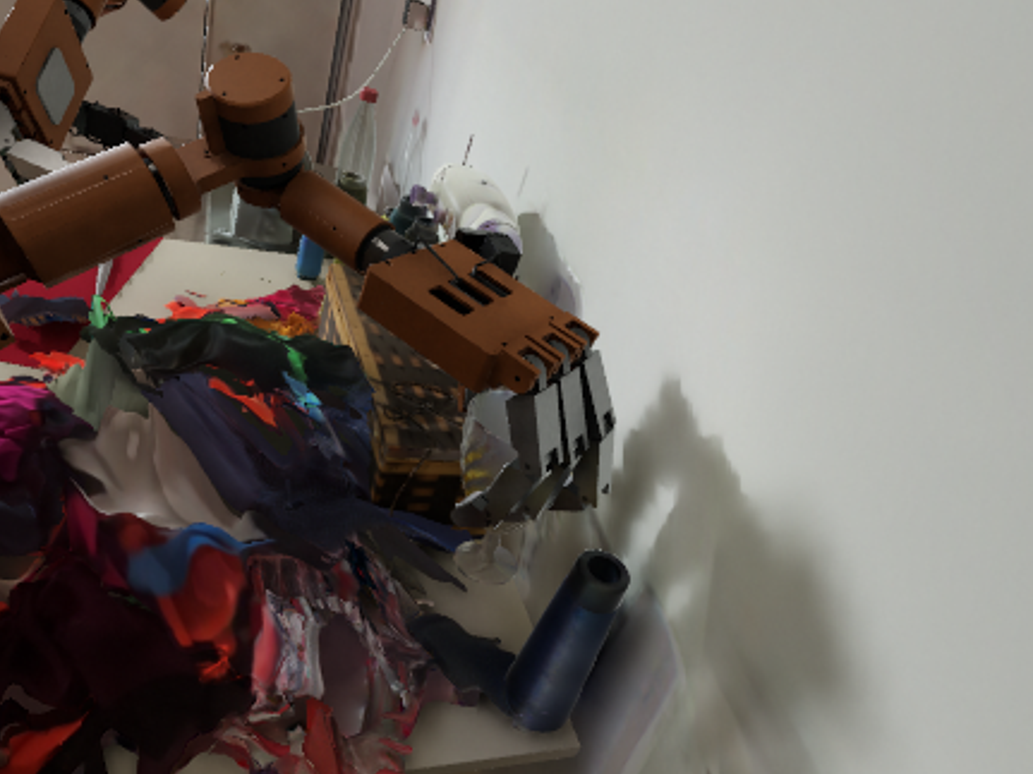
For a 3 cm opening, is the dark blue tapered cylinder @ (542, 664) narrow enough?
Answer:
No.
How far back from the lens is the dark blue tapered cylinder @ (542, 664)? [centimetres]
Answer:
67.5
